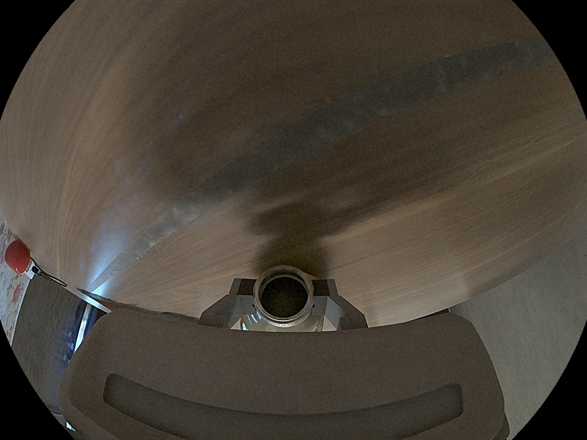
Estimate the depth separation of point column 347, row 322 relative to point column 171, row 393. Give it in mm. 44 millimetres
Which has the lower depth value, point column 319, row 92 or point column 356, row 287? Point column 319, row 92
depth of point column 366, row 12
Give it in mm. 50 millimetres
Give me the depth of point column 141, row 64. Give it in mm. 60 millimetres
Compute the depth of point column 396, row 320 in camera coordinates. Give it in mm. 372 millimetres
